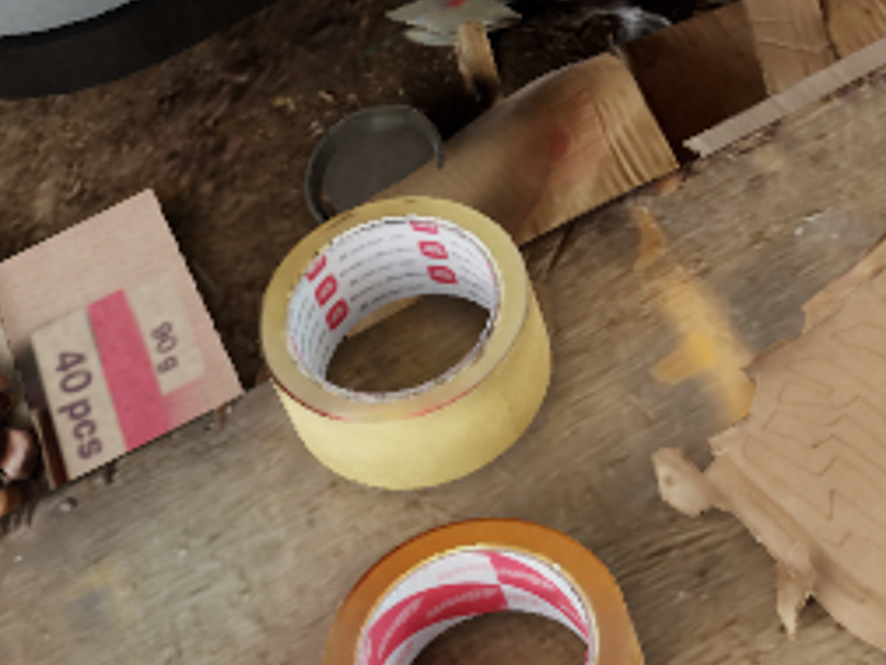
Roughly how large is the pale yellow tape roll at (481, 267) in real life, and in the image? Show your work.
Actual size ≈ 10.9 cm
Opposite edges: (344, 213), (472, 468)
Apparent size = √((472 − 344)² + (468 − 213)²) = 285 px
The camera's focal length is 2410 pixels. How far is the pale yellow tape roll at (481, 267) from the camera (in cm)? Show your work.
Distance = focal length × actual size / apparent size = 2410 × 10.9 / 285 = 92.2 cm
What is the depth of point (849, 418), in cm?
86.2
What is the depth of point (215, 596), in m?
0.87
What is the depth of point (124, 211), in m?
1.32
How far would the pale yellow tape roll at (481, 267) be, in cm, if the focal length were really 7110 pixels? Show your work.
Distance = focal length × actual size / apparent size = 7110 × 10.9 / 285 = 271.9 cm
